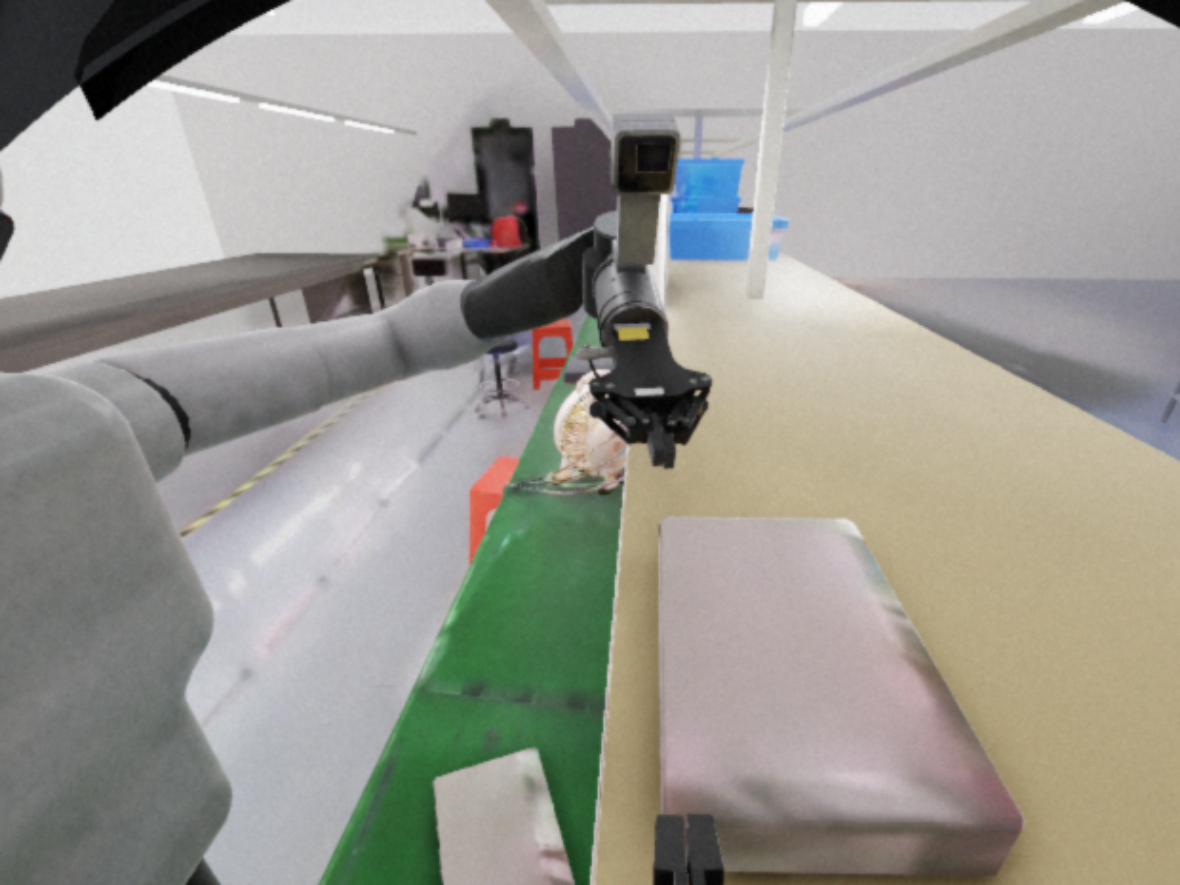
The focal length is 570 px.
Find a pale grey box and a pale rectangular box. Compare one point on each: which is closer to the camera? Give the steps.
Pale grey box: pixel (514, 815), depth ~ 60.1 cm
Pale rectangular box: pixel (769, 737), depth ~ 21.4 cm
Compare the depths: 21.4 < 60.1
Answer: pale rectangular box
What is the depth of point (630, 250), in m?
0.444
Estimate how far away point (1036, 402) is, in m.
0.629
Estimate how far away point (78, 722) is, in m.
0.320
